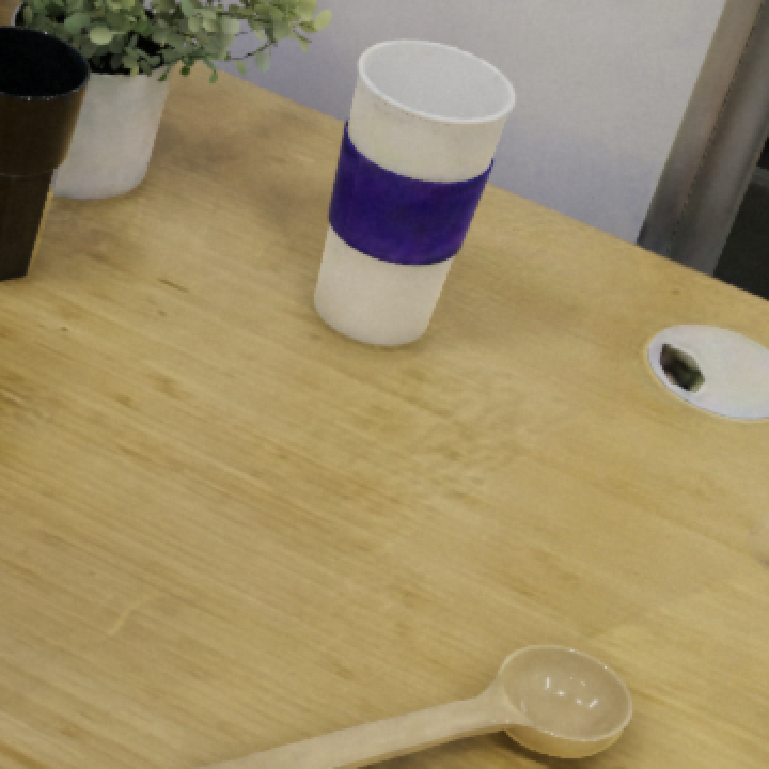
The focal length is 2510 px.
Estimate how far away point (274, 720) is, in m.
1.192
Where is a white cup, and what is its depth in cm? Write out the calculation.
Position in the image: (415, 193)
Opposite edges: (380, 345), (444, 44)
Size in pixels = √((444 − 380)² + (345 − 44)²) = 308 px
Actual size ≈ 17.5 cm
Distance from the camera = focal length × actual size / size in pixels = 2510 × 17.5 / 308 = 142.6 cm
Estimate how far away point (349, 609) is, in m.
1.265
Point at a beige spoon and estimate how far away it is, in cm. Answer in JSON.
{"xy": [558, 708], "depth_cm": 122.8}
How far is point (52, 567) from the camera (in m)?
1.252
